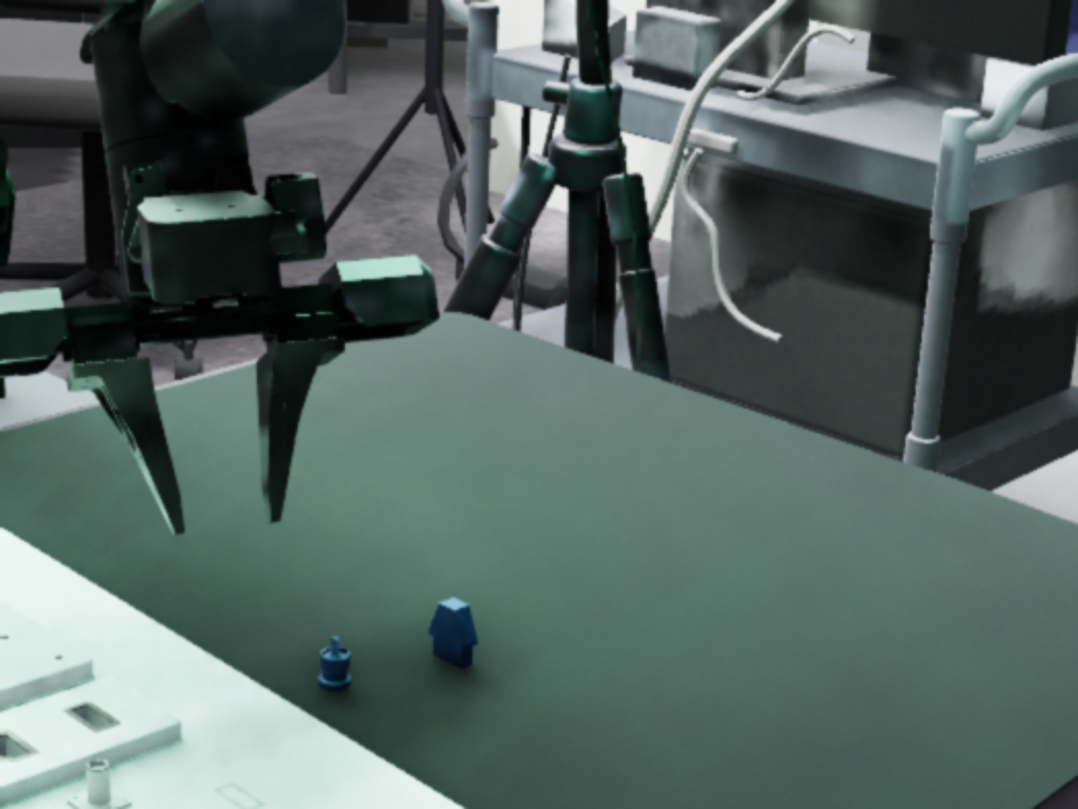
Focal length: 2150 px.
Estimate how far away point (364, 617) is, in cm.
96.5
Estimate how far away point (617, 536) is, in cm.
106.6
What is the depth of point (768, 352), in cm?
216.6
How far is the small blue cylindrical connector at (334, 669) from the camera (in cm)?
89.9
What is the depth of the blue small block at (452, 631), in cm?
93.9
